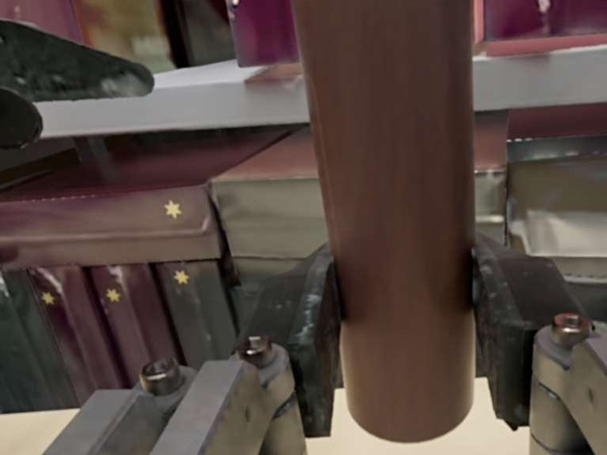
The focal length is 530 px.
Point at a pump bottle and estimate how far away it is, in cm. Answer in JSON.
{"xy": [386, 154], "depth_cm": 9.8}
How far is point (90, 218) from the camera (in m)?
0.433
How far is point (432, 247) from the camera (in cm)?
10.8
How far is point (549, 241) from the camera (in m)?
0.369
